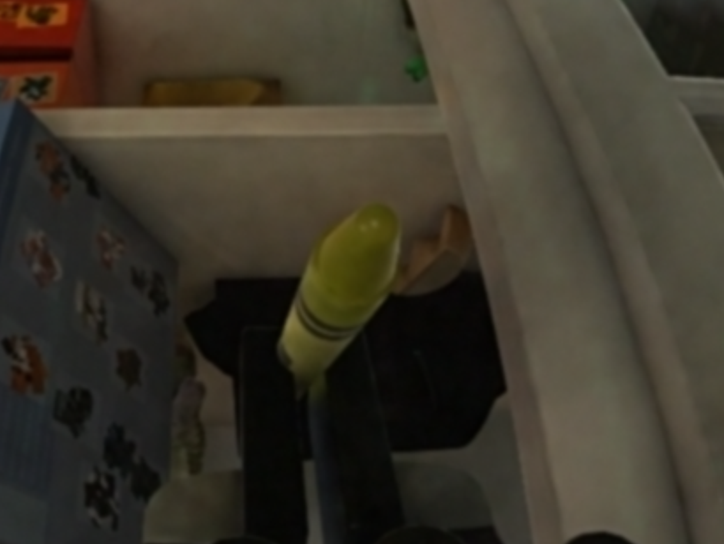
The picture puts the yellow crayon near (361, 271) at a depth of 55 mm.
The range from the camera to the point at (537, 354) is 243 mm.
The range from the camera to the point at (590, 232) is 275 mm.
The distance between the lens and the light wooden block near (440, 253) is 383 mm.
